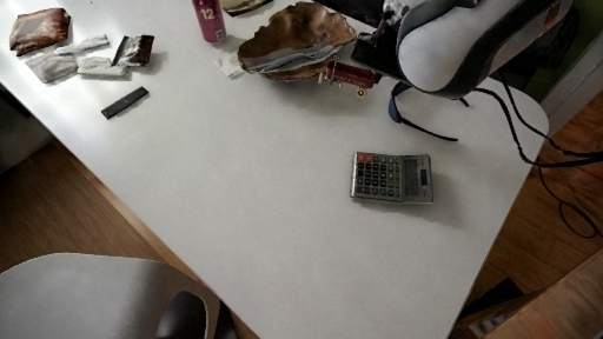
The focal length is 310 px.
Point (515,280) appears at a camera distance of 117 cm.
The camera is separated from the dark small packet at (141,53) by 77 cm.
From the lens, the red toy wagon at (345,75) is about 59 cm away.
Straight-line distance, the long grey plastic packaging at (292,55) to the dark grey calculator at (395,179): 37 cm.
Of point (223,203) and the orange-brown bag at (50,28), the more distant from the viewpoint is the orange-brown bag at (50,28).
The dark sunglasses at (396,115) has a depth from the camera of 65 cm.
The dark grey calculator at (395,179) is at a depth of 58 cm.
